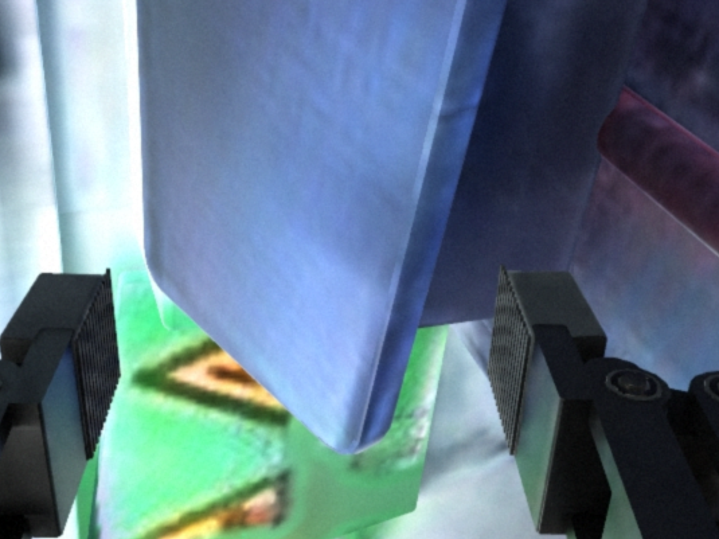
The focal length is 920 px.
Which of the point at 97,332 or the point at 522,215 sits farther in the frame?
the point at 522,215

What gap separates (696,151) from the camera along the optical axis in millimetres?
145

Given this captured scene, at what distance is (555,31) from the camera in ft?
0.479

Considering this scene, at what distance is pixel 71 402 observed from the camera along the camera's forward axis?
10.2cm

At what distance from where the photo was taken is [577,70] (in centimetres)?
15.2

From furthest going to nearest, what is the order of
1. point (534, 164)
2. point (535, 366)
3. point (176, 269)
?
point (176, 269) → point (534, 164) → point (535, 366)

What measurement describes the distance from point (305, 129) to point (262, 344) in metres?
0.051

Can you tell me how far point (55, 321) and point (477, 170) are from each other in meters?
0.079

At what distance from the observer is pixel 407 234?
0.131 metres

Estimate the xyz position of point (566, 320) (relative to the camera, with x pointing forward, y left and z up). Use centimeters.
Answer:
(10.6, -2.4, -0.6)

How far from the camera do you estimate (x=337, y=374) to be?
0.518 ft

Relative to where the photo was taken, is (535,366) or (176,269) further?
(176,269)

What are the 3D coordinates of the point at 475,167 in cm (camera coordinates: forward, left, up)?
(15.6, -2.0, 1.7)

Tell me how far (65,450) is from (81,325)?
1.4 centimetres

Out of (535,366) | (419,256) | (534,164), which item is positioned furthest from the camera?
(534,164)

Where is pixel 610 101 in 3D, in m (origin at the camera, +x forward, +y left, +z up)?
(0.158, -0.043, 0.029)

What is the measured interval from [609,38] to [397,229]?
0.051 metres

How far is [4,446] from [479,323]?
13.6 cm

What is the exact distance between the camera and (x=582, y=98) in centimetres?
15.6

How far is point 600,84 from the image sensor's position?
0.155m

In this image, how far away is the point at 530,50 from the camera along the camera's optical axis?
14.6 centimetres

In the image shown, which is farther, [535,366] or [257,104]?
[257,104]

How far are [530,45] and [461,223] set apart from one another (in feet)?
0.108
